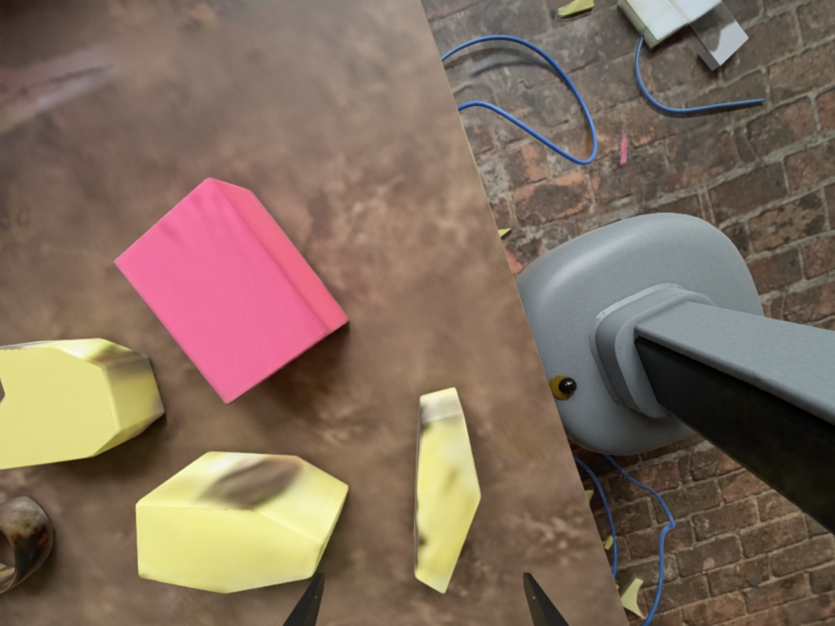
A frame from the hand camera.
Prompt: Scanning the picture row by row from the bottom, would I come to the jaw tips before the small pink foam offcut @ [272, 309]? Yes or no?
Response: Yes.

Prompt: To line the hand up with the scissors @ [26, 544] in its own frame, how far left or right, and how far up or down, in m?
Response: Left by 0.243 m, down by 0.054 m.

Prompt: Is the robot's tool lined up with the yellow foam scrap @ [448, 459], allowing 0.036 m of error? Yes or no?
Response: Yes.

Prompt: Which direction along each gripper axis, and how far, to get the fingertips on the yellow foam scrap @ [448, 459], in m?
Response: Right by 0.014 m, up by 0.011 m, forward by 0.055 m.

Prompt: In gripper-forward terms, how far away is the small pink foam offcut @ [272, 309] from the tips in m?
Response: 0.046 m.

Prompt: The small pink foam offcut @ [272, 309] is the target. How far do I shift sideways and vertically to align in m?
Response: Left by 0.073 m, up by 0.093 m.

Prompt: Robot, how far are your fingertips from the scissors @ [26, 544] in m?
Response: 0.259 m.

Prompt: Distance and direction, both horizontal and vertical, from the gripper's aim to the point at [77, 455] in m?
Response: Left by 0.187 m, up by 0.013 m.

